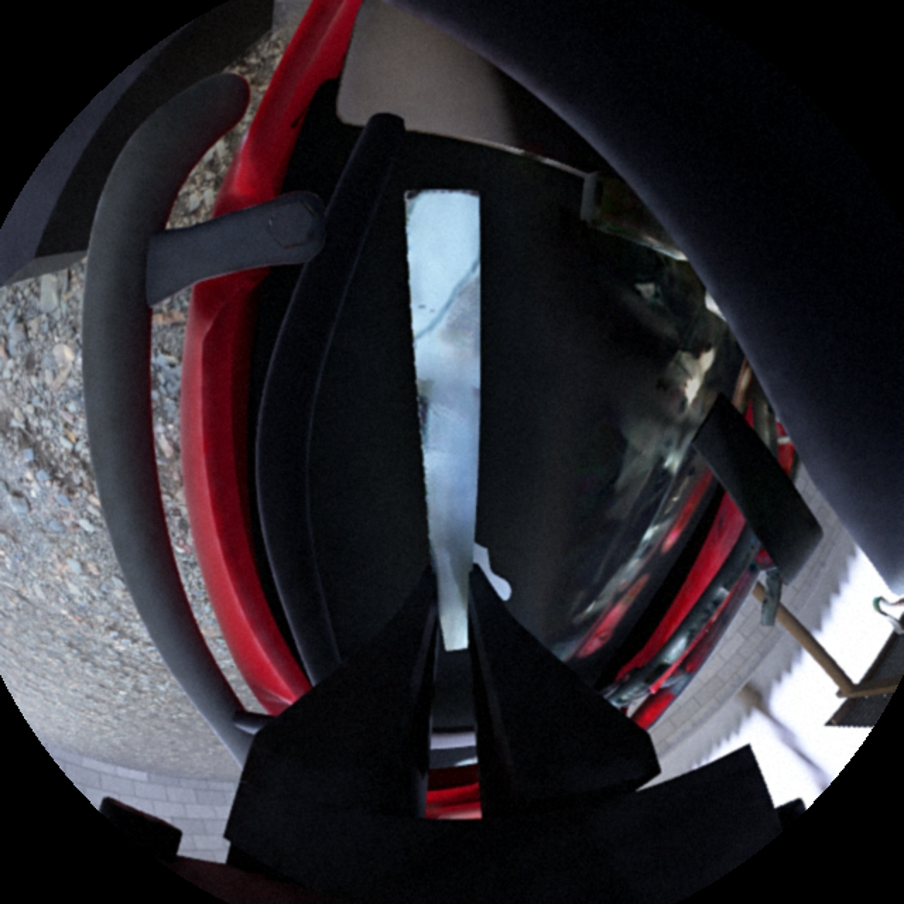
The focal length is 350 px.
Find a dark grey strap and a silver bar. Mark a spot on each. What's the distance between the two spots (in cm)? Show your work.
Dark grey strap: pixel (795, 526), depth: about 7.0 cm
Silver bar: pixel (452, 519), depth: about 8.4 cm
Gap in the image plane: about 10.9 cm
Depth gap = 8.4 - 7.0 = 1.4 cm
Total distance = sqrt(gap in the image plane^2 + depth gap^2) = sqrt(10.9^2 + 1.4^2) = 11.0 cm
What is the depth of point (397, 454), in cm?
10.5
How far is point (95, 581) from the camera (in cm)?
56.8
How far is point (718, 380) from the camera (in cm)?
11.7
